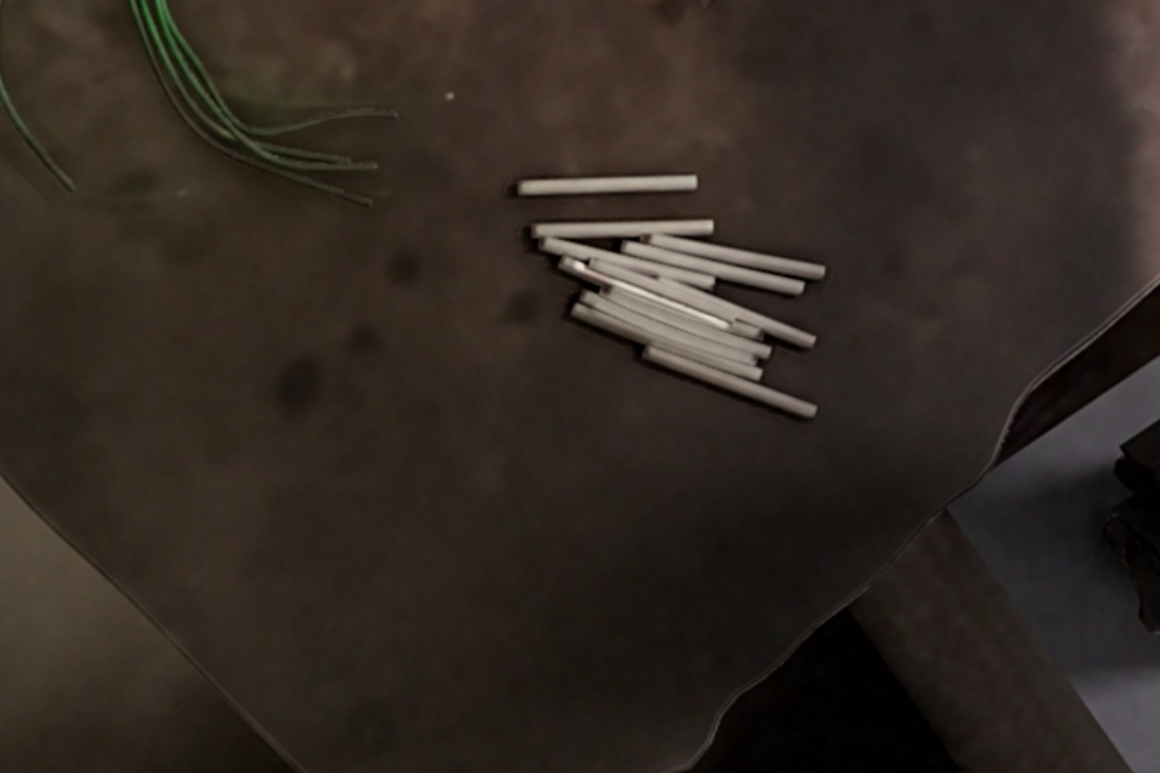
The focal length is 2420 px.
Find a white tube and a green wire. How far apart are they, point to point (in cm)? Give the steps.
White tube: pixel (566, 263), depth ≈ 87.1 cm
Green wire: pixel (393, 115), depth ≈ 88.6 cm
Gap in the image plane ≈ 8.4 cm
Depth gap = 88.6 − 87.1 = 1.5 cm
Distance = √(gap in the image plane² + depth gap²) = √(8.4² + 1.5²) = 8.5 cm
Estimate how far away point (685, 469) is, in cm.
86.2
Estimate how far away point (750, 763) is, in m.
1.696
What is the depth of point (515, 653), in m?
0.859
